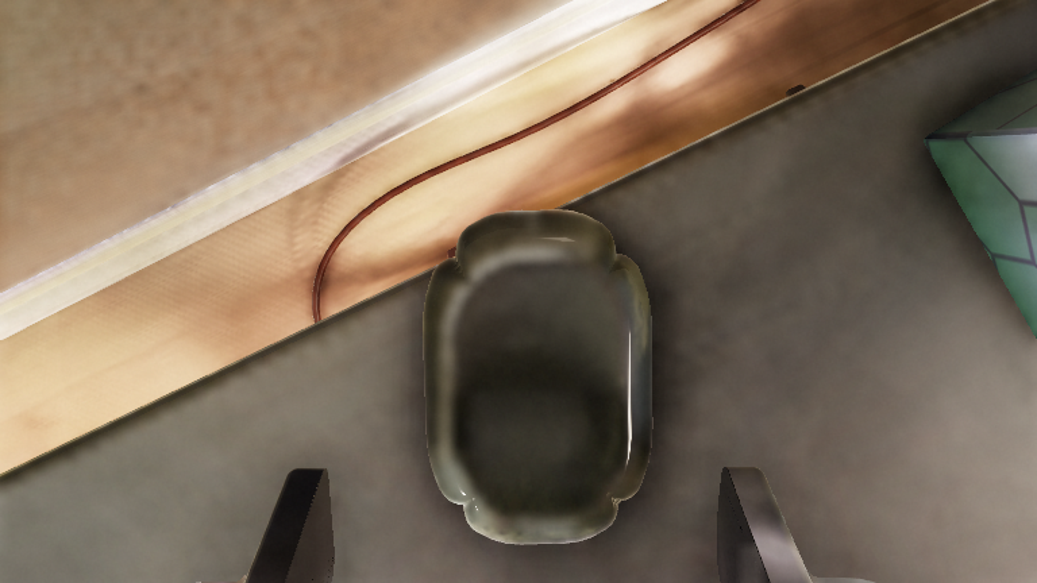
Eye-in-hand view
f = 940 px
true width of the small dark container (cm) = 4.5
the small dark container length (cm) = 6.7
camera proximity the lamp cord vs the small dark container = small dark container
the lamp cord at (x=419, y=177) to the small dark container at (x=543, y=419) straight line (cm) = 68.3
